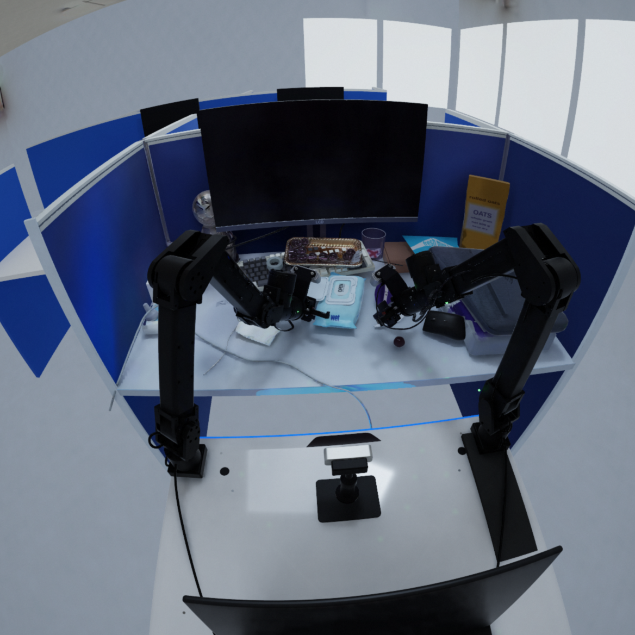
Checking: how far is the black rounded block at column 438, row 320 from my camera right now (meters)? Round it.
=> Along the camera's viewing axis, the black rounded block at column 438, row 320 is 0.87 meters out.
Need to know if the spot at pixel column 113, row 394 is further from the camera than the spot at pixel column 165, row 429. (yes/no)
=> Yes
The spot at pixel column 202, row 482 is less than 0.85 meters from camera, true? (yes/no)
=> Yes
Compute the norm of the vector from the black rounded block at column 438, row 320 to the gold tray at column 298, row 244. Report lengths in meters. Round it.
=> Measured point to point, the black rounded block at column 438, row 320 and the gold tray at column 298, row 244 are 0.49 meters apart.
